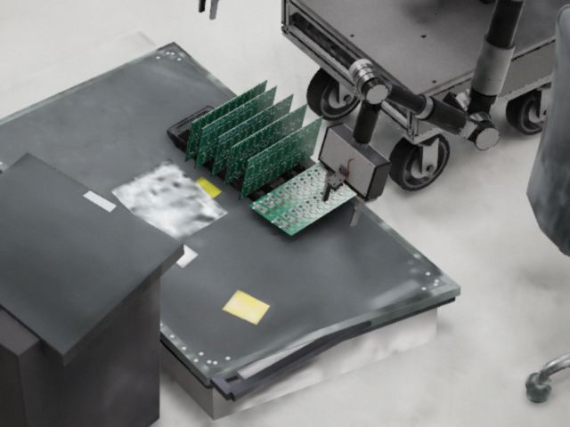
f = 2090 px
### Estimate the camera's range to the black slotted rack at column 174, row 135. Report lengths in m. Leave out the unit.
4.7

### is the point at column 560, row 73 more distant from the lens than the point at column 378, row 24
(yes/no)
no

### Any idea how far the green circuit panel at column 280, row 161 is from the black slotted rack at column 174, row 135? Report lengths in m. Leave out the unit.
0.3

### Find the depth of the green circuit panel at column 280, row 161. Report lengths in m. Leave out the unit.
4.5

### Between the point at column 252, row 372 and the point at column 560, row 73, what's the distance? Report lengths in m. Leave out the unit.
0.9

